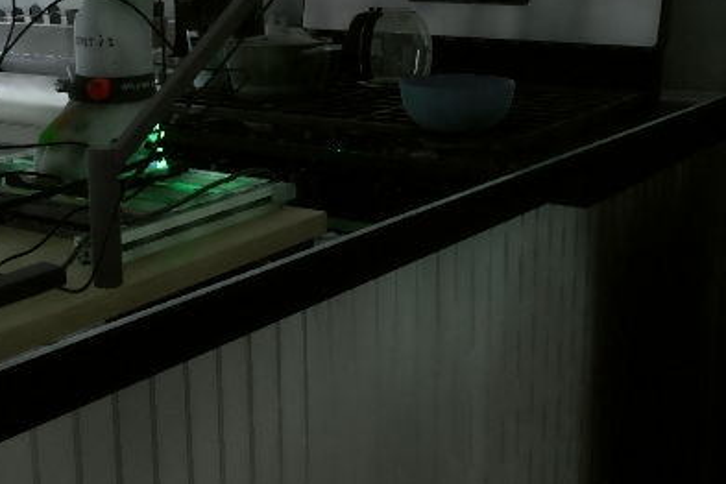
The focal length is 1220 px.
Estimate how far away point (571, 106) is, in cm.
199.7
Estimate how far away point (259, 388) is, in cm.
114.1
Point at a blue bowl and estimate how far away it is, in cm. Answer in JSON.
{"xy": [479, 111], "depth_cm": 174.5}
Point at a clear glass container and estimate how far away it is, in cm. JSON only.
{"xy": [390, 52], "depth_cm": 221.2}
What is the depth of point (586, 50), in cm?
222.4
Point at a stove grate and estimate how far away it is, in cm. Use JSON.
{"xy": [538, 115], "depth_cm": 192.4}
